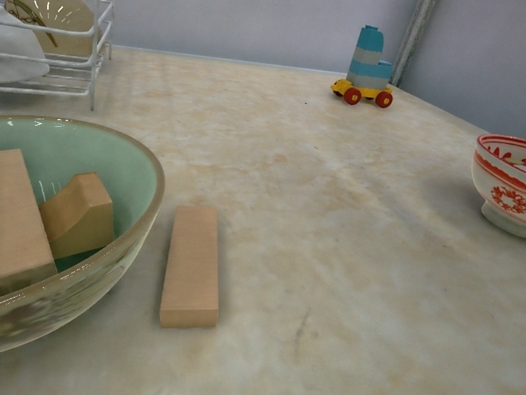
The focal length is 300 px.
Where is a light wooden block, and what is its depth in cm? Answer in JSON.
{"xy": [194, 232], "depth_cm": 17.4}
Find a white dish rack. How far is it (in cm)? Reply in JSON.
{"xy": [94, 74], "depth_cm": 30.1}
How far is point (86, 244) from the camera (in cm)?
13.3
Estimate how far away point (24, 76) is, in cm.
28.4
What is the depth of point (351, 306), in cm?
16.8
